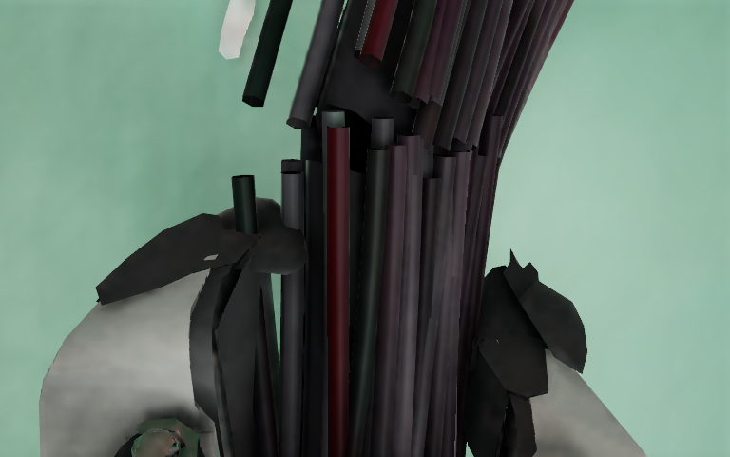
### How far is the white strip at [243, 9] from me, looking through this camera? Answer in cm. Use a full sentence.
The scene depth at the white strip at [243, 9] is 20.2 centimeters.

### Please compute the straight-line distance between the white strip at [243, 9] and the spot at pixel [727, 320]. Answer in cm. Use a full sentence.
The actual distance between the white strip at [243, 9] and the spot at pixel [727, 320] is close to 16.1 centimeters.

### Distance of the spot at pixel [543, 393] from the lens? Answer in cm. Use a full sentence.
The scene depth at the spot at pixel [543, 393] is 10.5 centimeters.

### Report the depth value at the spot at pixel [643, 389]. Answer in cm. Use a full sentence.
The distance from the camera to the spot at pixel [643, 389] is 21.8 centimeters.

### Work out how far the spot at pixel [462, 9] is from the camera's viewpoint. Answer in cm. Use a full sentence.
Looking through the camera, the spot at pixel [462, 9] is about 10.1 centimeters away.

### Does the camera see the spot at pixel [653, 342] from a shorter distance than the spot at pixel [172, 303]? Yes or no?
No

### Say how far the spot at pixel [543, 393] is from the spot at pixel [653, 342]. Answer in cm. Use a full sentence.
The estimated distance from the spot at pixel [653, 342] to the spot at pixel [543, 393] is 12.6 centimeters.

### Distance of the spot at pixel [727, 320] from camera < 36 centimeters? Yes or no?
Yes

